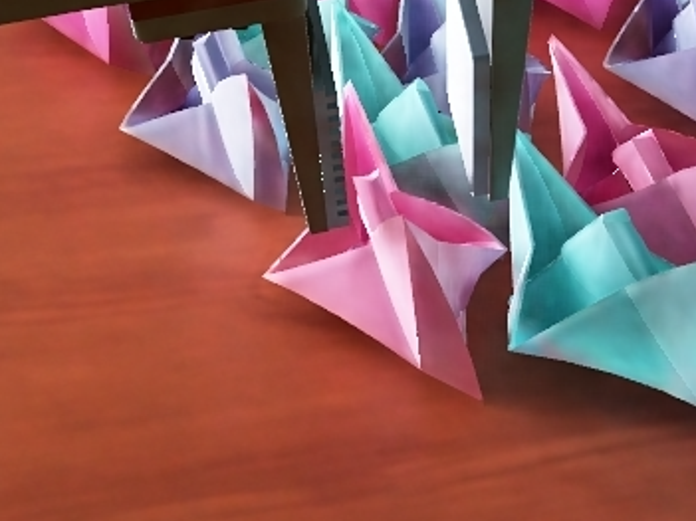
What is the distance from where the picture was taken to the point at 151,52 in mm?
548

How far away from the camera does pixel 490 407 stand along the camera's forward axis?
1.353 feet

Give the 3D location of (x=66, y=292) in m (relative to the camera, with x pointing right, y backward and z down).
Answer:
(-0.054, -0.442, 0.006)

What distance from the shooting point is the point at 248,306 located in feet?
1.45

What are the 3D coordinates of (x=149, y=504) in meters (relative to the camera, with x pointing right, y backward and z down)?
(-0.032, -0.376, 0.040)

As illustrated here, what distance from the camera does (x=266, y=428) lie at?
1.313 ft

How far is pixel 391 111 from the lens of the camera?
18.92 inches

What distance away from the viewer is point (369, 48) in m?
0.49

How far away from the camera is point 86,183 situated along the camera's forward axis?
1.604 ft

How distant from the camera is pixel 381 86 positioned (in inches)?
19.37

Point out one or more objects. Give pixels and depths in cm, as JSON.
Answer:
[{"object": "pink paper boat", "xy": [361, 270], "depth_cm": 42.7}]
